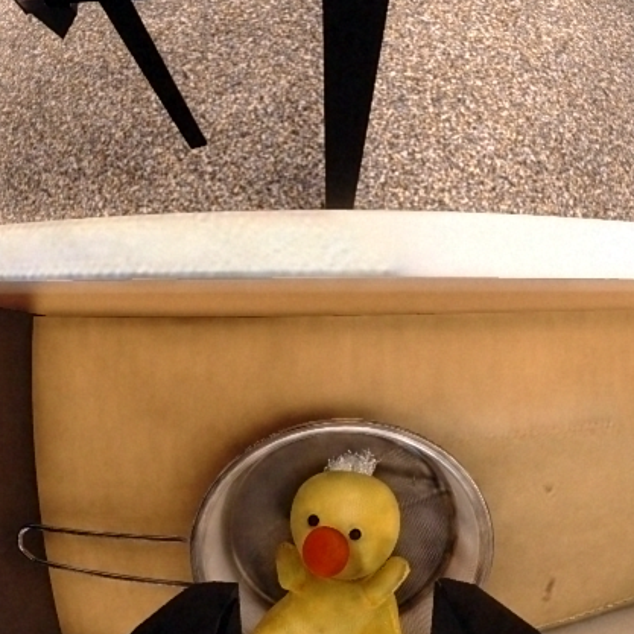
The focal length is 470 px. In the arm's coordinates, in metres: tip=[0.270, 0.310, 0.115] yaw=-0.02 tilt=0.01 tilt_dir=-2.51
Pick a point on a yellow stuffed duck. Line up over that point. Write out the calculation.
Yellow stuffed duck: pixel (342, 504)
Going straight down, the gripper lands at: (334, 575)
Gap right in the image ~ 0.003 m
Gap up in the image ~ 0.021 m
Image right, in the arm's axes = (cos(yaw), sin(yaw)) = (cos(-0.02), sin(-0.02)) = (1.000, -0.020)
Image up, in the arm's axes = (-sin(yaw), cos(yaw)) = (0.020, 1.000)
Move = gap right * image right + gap up * image up = 0.003 * (1.000, -0.020) + 0.021 * (0.020, 1.000) = (0.003, 0.021) m
New position = tip + move = (0.270, 0.310) + (0.003, 0.021) = (0.273, 0.331) m
Distance to move = sqrt(0.003**2 + 0.021**2) = 0.021 m
Already lined up (within 0.02 m)? 0.021 >= 0.02, so no
